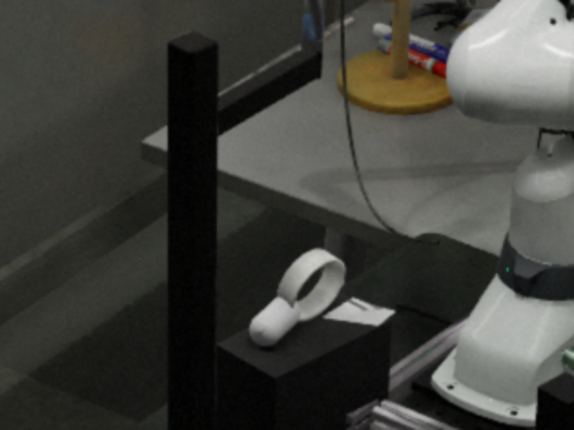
**Along the viewing direction, how far away is the wooden peg stand near (369, 82)?**
about 4.24 meters

**Of the spot at (463, 104) and the spot at (97, 61), which sits deeper in the scene?**
the spot at (97, 61)

**Give an estimate of the distance between the wooden peg stand near (369, 82) and the white ring near (268, 325).**
about 0.97 meters

**What distance separates the white ring near (268, 325) from the camera?**
about 3.33 meters

**From the spot at (268, 398), how far is the spot at (463, 104)?**
about 0.36 meters

